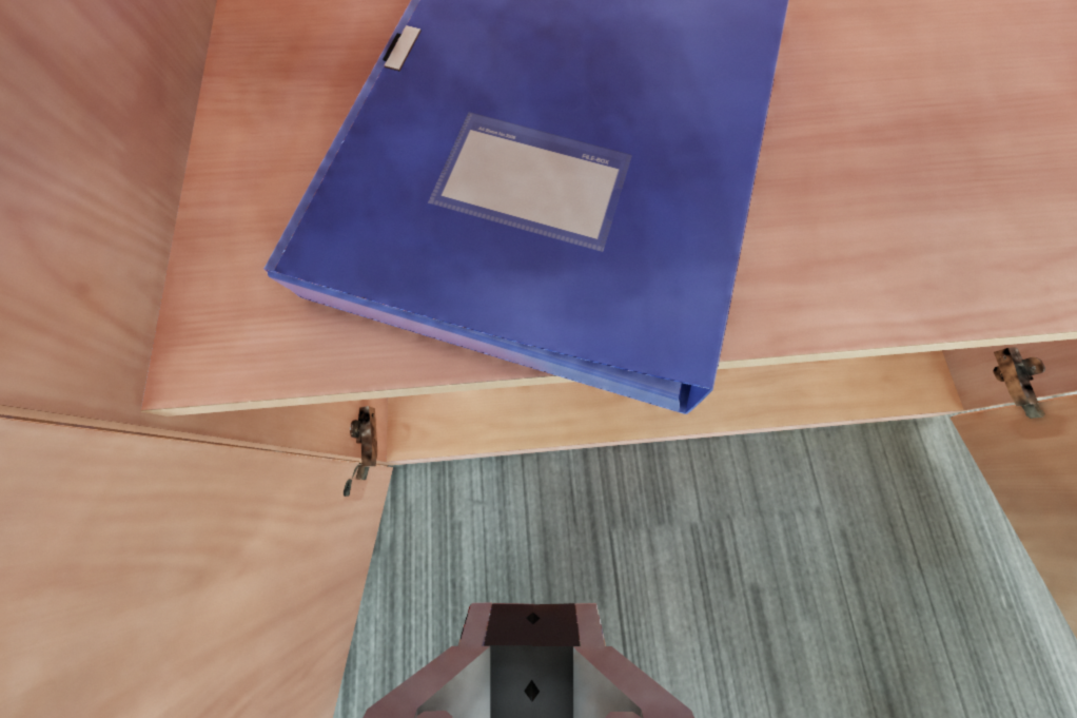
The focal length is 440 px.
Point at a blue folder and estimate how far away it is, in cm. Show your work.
Pixel: (560, 182)
Opposite edges: (367, 77), (752, 192)
Span in the image = sqrt((752 - 367)^2 + (192 - 77)^2) = 402 px
True span ≈ 23.4 cm
Depth = focal length * true span / span in the image = 440 * 23.4 / 402 = 25.6 cm
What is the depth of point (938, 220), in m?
0.283
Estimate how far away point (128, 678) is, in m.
0.253
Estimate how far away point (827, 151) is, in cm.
29.9
